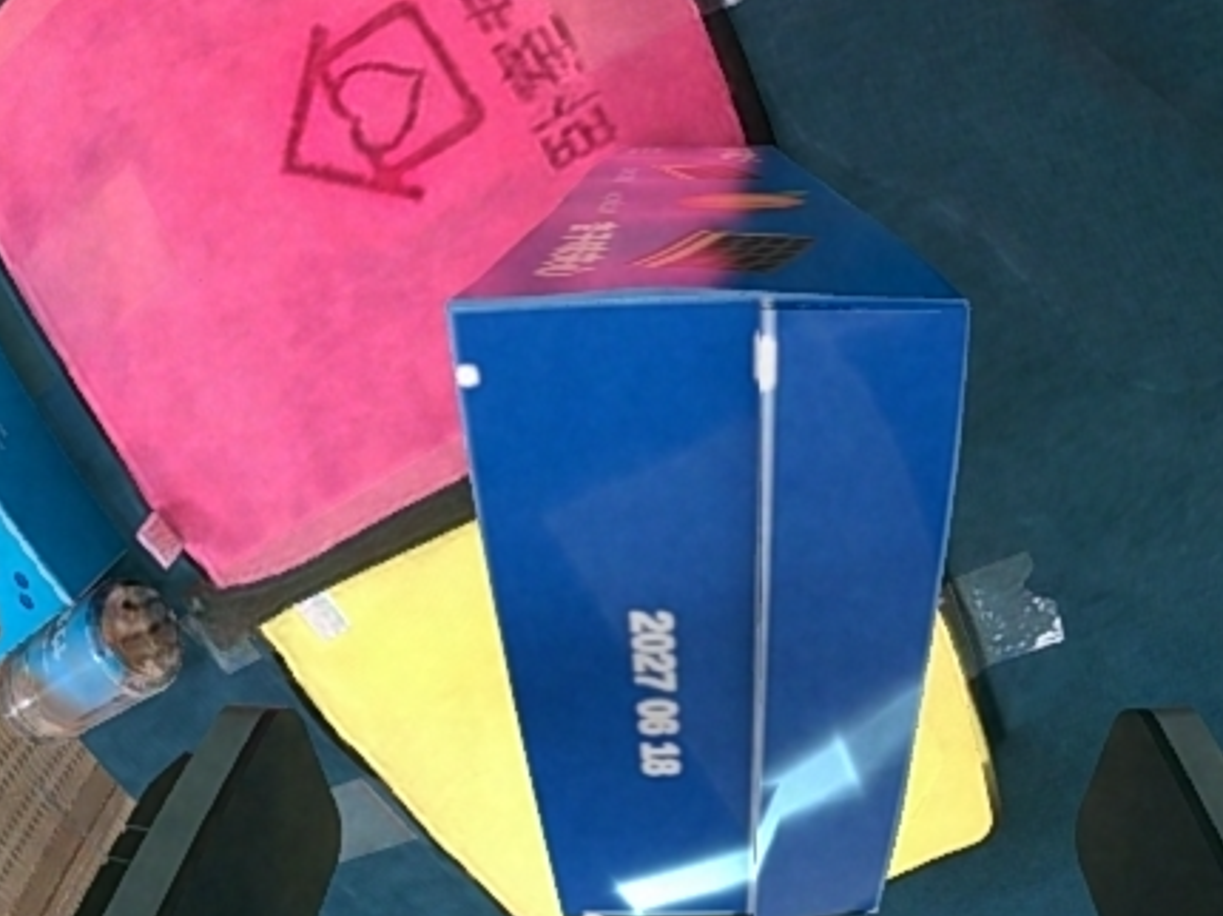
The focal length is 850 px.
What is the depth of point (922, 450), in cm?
8.6
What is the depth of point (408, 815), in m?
0.426
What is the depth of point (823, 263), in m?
0.091
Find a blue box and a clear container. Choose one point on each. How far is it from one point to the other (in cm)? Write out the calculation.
Blue box: at (772, 388), depth ≈ 8.0 cm
Clear container: at (100, 664), depth ≈ 30.6 cm
Offset in the image plane ≈ 28.1 cm
Depth offset = 30.6 - 8.0 = 22.6 cm
Straight-line distance = √(offset in the image plane² + depth offset²) = √(28.1² + 22.6²) = 36.1 cm
